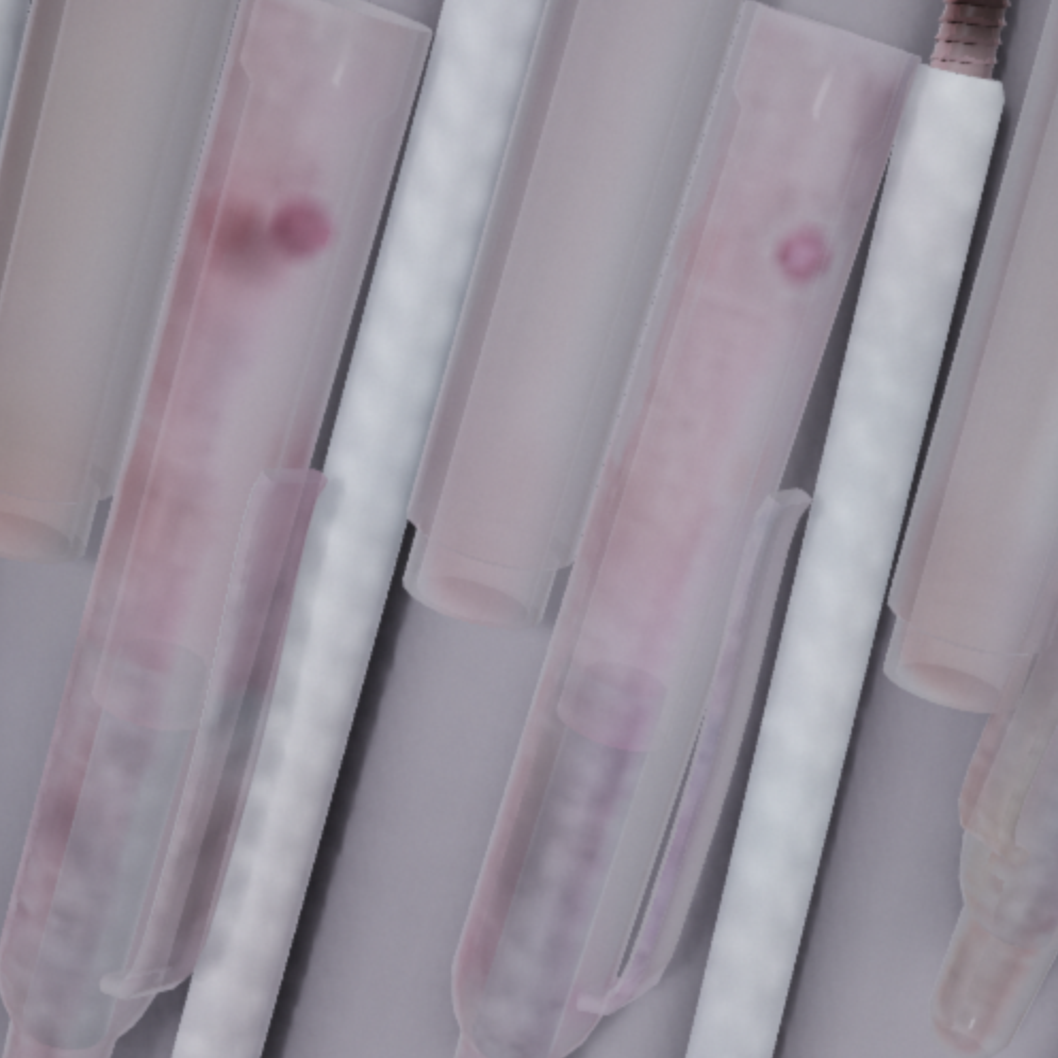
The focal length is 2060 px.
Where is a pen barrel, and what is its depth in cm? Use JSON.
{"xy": [552, 433], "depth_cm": 12.4}
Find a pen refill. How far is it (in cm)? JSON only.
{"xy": [744, 1042], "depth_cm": 14.4}
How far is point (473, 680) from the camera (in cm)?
14.1
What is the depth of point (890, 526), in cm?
13.2
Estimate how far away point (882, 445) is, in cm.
13.0
